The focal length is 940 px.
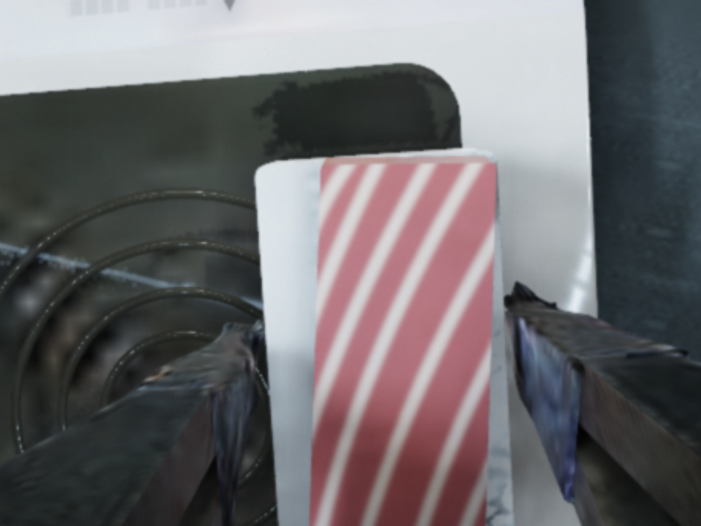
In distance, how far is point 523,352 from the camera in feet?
0.45

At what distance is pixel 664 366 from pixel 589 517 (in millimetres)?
24

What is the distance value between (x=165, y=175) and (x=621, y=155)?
99 millimetres

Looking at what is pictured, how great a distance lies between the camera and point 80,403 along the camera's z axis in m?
0.18

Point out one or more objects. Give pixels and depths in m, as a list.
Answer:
- red white striped block (419, 451): 0.132 m

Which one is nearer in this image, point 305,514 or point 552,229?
point 305,514

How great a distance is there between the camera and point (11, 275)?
0.567 ft

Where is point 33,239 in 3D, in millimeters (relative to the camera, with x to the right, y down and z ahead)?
(-59, -4, 172)

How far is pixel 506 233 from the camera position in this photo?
173mm

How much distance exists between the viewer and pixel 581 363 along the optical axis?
11.9 centimetres

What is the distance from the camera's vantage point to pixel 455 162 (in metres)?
0.13

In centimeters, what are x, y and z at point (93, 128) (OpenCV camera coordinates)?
(-4.7, -2.5, 17.0)

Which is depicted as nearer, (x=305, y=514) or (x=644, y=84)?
(x=305, y=514)

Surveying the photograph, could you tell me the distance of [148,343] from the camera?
17.5 cm

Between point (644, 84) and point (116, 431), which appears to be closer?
point (116, 431)

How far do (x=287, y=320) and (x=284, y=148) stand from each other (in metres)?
0.04

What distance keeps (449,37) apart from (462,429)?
7.3cm

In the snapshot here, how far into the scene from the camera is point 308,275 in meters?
0.14
